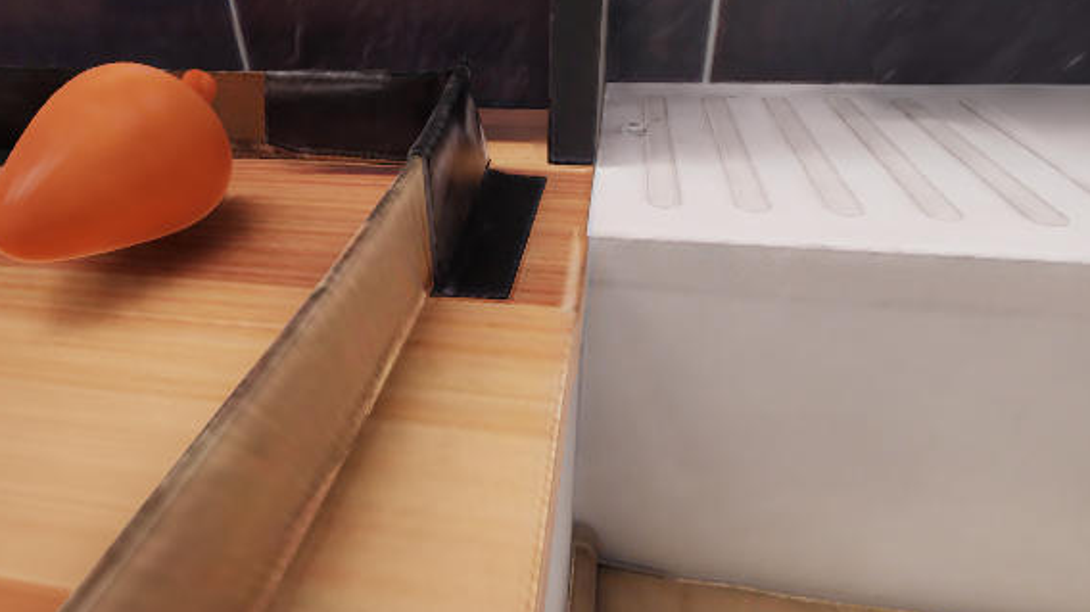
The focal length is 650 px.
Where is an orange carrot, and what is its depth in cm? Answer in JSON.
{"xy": [64, 198], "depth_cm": 10.3}
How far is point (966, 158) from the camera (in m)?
0.154
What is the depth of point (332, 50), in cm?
20.6
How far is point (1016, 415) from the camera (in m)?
0.132
